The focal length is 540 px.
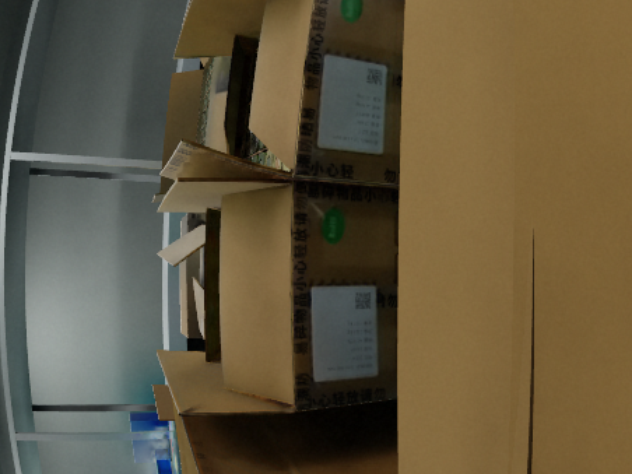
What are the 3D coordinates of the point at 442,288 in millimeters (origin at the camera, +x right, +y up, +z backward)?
(54, -23, -227)

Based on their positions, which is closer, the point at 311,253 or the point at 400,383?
the point at 400,383

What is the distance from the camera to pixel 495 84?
19.4 cm

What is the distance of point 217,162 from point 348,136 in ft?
0.370

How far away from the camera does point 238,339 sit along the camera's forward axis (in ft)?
1.573

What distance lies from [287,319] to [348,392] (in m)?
0.083

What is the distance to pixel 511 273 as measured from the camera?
181 millimetres

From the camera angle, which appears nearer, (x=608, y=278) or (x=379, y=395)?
(x=608, y=278)

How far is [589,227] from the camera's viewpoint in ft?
0.484

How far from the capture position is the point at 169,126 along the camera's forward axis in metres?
1.217

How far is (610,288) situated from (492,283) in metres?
0.057

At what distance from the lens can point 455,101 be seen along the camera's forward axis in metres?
0.221

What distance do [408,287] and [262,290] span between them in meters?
0.226

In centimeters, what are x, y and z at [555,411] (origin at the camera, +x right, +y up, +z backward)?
(7.6, -5.9, -15.7)

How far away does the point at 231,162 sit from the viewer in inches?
16.89

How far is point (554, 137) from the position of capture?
0.161 metres

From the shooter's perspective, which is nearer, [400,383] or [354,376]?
[400,383]

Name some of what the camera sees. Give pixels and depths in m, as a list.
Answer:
- carton [326,280]: 0.448 m
